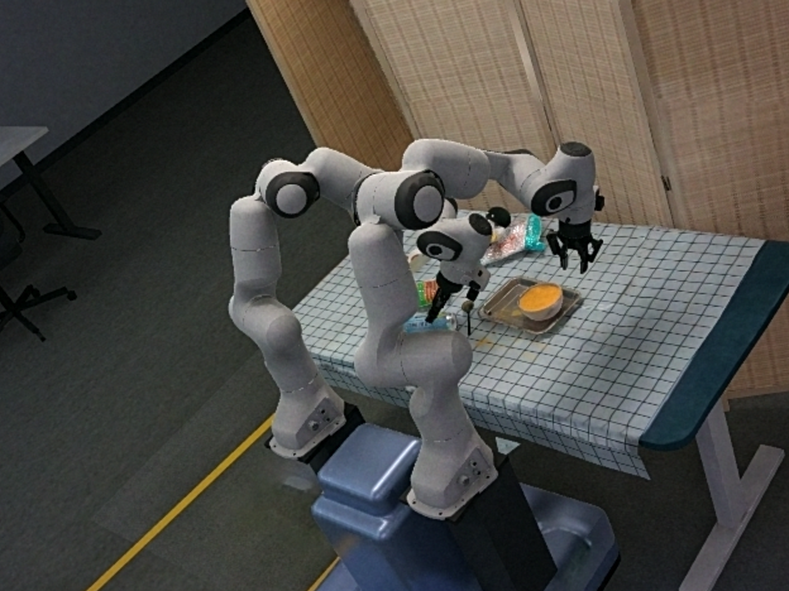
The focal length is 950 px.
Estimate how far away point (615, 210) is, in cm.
281.7
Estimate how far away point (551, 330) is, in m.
2.418
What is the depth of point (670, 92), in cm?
235.9
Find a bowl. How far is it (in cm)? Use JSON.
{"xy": [534, 304], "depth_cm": 244.4}
